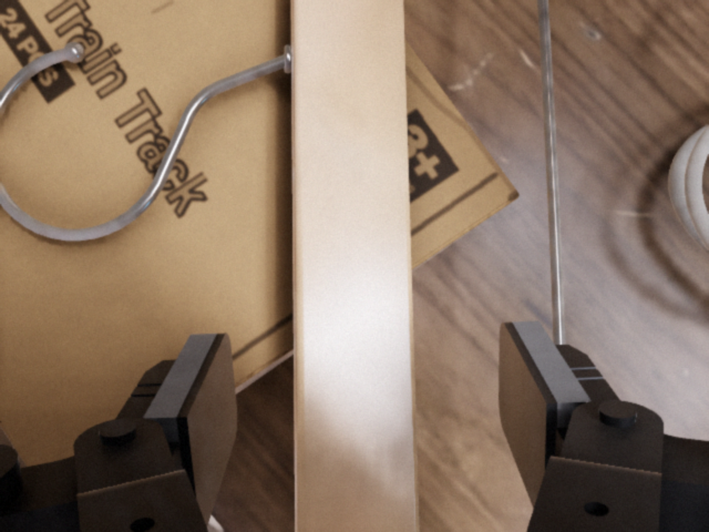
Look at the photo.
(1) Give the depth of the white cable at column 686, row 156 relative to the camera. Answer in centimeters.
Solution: ~26.4 centimeters
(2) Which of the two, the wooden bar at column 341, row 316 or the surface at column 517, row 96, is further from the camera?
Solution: The surface at column 517, row 96
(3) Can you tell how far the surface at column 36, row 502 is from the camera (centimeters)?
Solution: ~10.5 centimeters
